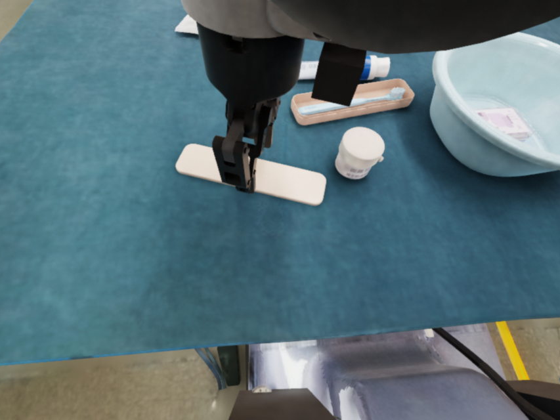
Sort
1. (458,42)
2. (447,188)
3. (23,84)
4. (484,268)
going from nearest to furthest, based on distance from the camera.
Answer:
(458,42)
(484,268)
(447,188)
(23,84)

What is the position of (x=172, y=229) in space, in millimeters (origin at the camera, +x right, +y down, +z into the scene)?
(-128, 23, 300)

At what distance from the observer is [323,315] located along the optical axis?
26.9 centimetres

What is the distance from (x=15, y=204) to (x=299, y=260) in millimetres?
346

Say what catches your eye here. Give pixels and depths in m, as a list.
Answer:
- light blue toothbrush (312, 109): 0.392 m
- small round jar (355, 174): 0.337 m

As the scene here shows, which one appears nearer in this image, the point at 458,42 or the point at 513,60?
the point at 458,42

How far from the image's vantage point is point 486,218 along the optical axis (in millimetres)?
338

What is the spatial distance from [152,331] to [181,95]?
341 millimetres

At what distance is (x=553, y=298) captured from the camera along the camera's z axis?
29.6 cm

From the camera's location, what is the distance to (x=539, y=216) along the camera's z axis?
34.5 centimetres

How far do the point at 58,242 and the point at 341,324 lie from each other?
0.328m

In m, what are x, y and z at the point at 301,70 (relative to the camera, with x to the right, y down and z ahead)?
(0.035, -0.235, 0.426)

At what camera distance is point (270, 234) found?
30.6 centimetres

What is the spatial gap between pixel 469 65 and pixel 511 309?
37.2 cm

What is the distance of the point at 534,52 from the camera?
15.49 inches

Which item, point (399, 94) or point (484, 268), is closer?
point (484, 268)

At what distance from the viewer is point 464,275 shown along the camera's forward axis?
30.0 centimetres

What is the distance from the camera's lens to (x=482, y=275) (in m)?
0.302
